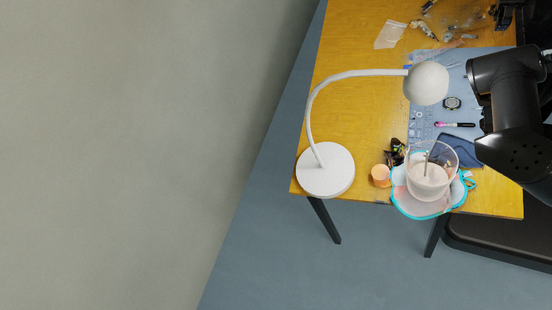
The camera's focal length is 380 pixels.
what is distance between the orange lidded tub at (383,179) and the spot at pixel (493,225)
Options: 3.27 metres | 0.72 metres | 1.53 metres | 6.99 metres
0.72 metres
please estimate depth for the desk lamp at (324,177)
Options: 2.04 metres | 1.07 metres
1.07 metres
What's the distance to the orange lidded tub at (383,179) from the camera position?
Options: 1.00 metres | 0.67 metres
1.00 metres
